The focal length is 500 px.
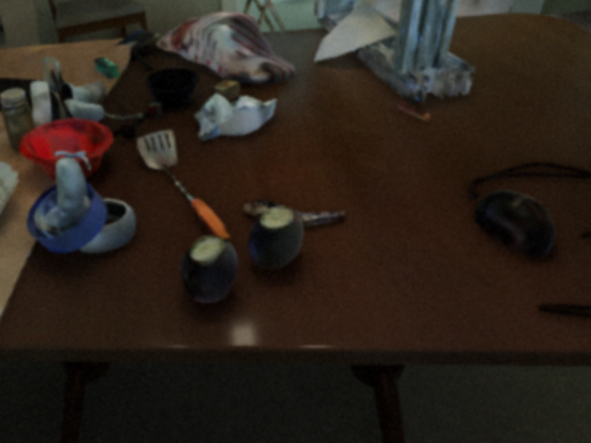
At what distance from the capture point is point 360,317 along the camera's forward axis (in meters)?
0.532

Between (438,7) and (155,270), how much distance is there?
0.616 m

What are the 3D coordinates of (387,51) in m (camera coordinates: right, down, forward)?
(0.156, -0.314, 1.006)

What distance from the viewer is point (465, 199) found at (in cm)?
70.3

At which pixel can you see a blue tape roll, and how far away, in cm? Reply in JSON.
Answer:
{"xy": [91, 227], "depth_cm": 54.3}

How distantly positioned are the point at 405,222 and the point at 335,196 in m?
0.096

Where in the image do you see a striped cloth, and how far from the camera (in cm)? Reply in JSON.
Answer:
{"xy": [233, 61], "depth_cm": 97.2}

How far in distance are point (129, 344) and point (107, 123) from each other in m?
0.521

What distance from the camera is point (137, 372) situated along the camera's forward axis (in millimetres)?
1342

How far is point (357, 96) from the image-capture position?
0.948 meters

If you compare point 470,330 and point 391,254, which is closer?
point 470,330

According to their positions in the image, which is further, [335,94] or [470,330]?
[335,94]

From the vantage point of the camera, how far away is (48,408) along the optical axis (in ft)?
4.013

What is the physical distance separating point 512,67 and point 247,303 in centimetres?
75.8

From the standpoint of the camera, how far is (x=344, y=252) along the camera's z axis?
2.003 ft

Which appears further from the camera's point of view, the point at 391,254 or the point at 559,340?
the point at 391,254

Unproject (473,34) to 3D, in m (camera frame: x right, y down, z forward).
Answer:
(0.354, -0.393, 1.187)

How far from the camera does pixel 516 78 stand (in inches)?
39.41

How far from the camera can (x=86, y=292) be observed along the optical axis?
0.532 m
